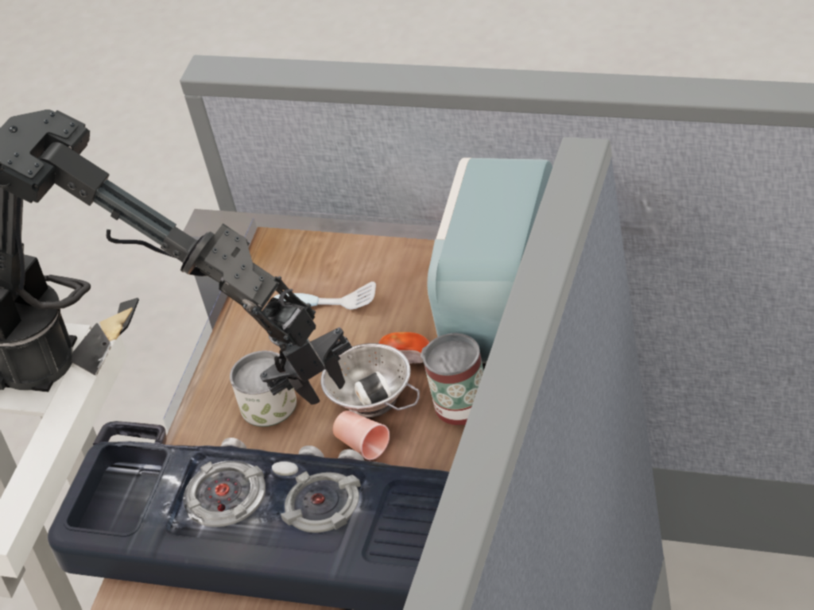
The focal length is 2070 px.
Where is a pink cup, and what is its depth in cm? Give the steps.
Location: (354, 427)
Endpoints: (334, 421), (386, 447)
Span in pixels = √((386 − 334)² + (447 − 421)²) = 58 px
Physical span ≈ 6.2 cm
Depth = focal length × physical span ÷ span in pixels = 2070 × 6.2 ÷ 58 = 221.3 cm
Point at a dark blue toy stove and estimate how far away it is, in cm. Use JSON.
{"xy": [337, 546], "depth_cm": 208.5}
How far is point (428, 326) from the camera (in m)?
2.350
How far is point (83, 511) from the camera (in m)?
2.212
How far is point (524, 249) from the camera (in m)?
2.194
